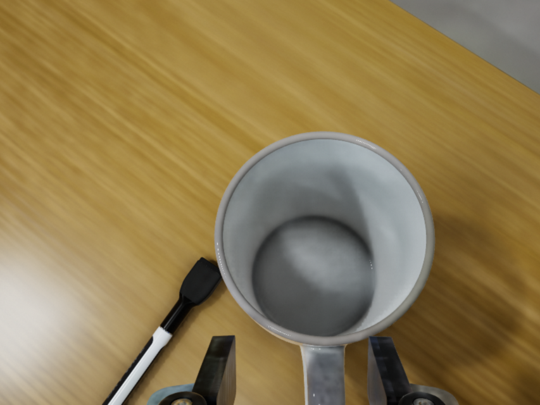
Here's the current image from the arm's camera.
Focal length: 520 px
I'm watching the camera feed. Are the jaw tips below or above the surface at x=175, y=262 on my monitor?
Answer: below
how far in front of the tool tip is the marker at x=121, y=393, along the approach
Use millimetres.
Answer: roughly 110 mm
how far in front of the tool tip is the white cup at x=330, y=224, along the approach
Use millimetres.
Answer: roughly 161 mm
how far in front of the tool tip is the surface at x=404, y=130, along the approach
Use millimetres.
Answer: roughly 199 mm
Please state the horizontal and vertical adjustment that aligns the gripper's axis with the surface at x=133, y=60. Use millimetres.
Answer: left by 119 mm and up by 111 mm
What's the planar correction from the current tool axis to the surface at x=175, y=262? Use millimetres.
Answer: left by 79 mm and down by 17 mm
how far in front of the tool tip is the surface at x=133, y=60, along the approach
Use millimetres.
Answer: roughly 225 mm
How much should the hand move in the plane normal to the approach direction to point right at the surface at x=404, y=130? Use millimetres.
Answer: right by 71 mm and up by 63 mm
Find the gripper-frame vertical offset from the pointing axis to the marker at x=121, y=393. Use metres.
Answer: down by 0.080 m
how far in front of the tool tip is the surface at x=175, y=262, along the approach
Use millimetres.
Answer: roughly 156 mm
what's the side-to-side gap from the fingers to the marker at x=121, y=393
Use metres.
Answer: left by 0.102 m
